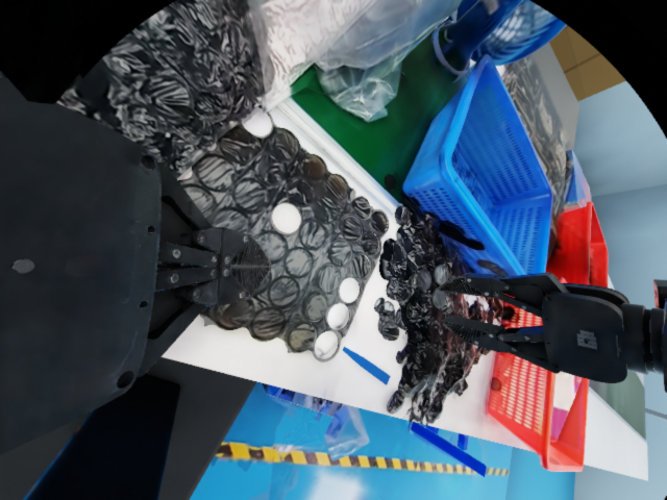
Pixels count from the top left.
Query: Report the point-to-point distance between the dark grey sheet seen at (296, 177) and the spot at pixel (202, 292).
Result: Roughly 206 mm.
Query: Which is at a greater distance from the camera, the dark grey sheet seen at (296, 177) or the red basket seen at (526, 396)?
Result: The red basket is the more distant one.
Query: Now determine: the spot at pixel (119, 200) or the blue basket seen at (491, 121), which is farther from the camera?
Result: the blue basket seen at (491, 121)
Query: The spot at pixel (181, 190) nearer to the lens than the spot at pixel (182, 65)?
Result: Yep.
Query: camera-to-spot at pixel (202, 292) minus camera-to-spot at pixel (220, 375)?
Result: -549 mm, approximately.
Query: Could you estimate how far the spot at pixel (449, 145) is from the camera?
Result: The spot at pixel (449, 145) sits about 276 mm away.
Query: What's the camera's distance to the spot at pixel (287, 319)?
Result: Its depth is about 264 mm.
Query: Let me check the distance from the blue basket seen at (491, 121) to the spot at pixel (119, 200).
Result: roughly 602 mm
